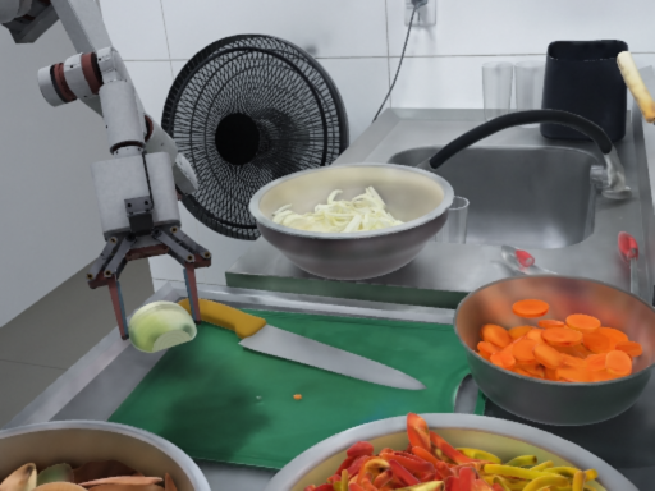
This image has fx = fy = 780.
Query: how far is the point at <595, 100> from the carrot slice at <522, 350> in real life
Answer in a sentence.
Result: From the carrot slice at <522, 350> to the point at <595, 100> it is 92.5 centimeters.
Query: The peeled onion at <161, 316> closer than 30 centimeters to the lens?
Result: No
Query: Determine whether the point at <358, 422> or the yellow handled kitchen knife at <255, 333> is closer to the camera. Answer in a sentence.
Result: Between the yellow handled kitchen knife at <255, 333> and the point at <358, 422>, the nearer to the camera turns out to be the point at <358, 422>.
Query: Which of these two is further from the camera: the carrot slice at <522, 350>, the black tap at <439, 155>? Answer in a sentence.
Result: Of the carrot slice at <522, 350> and the black tap at <439, 155>, the more remote from the camera is the black tap.
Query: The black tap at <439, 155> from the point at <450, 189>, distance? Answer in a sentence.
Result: The segment joining the black tap at <439, 155> and the point at <450, 189> has a length of 14.2 centimeters.
